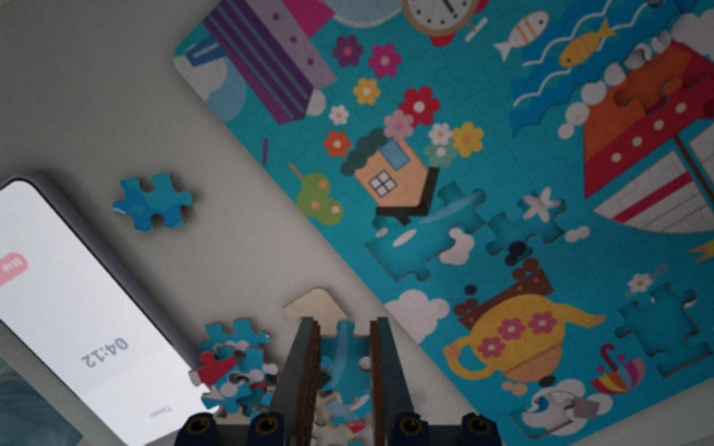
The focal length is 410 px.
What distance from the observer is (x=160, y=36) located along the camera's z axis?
7.18 inches

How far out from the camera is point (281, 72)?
180mm

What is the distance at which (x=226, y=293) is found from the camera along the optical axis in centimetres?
22.7

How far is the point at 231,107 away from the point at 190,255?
0.09 metres

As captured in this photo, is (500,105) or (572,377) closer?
(500,105)

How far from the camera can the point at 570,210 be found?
0.639 ft

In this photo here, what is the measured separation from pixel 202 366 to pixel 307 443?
0.441 feet

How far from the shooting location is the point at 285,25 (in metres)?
0.17

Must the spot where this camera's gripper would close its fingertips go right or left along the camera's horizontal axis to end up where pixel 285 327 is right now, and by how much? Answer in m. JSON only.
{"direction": "left", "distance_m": 0.036}

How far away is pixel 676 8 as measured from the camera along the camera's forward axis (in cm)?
16.3

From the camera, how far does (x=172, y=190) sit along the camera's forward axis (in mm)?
204

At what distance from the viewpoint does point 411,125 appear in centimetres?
18.5

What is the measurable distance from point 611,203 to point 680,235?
1.53 inches

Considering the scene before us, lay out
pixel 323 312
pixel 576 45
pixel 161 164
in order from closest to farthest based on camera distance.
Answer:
pixel 576 45, pixel 161 164, pixel 323 312

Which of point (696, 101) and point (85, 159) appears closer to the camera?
point (696, 101)

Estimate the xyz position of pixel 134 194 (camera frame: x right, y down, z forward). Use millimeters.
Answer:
(-113, -14, 206)

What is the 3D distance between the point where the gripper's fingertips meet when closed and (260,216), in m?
0.08

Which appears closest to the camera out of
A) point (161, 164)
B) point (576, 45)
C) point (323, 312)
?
point (576, 45)

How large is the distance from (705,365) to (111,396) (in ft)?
1.11

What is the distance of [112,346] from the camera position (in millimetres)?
232

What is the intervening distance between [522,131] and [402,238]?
0.246ft

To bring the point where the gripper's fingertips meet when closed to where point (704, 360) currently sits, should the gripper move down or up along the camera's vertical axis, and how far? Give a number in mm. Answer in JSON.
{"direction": "down", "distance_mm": 24}

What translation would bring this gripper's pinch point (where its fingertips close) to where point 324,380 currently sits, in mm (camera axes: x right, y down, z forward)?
(-9, 19, 7)

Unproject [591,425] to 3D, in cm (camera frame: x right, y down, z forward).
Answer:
(13.8, 11.9, 23.9)

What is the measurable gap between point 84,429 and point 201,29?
0.873ft

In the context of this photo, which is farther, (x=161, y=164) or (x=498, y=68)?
(x=161, y=164)

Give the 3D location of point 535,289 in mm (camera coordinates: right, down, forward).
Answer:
(92, 34, 211)
